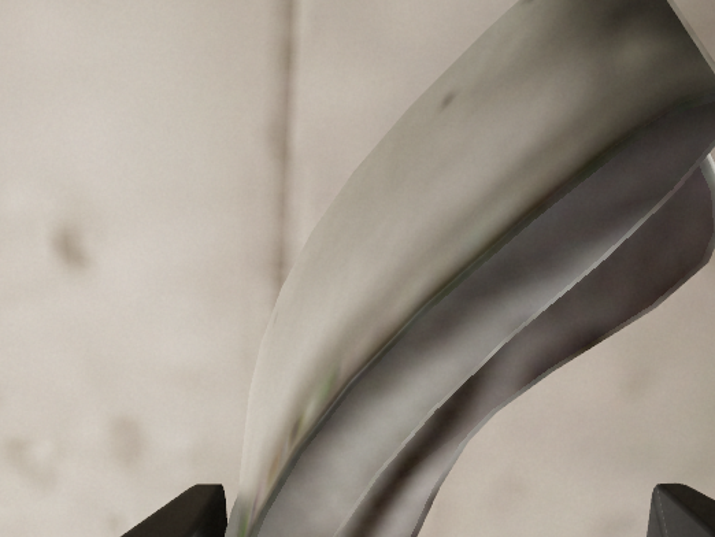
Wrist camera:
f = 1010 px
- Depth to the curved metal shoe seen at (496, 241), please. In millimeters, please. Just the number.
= 62
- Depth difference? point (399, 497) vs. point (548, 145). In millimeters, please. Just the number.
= 24
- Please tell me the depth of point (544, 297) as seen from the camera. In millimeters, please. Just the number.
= 64
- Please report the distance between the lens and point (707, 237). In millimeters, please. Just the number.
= 72
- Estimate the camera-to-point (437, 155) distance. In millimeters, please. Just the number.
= 76
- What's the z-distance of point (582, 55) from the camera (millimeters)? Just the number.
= 67
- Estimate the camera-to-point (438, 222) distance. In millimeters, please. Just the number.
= 69
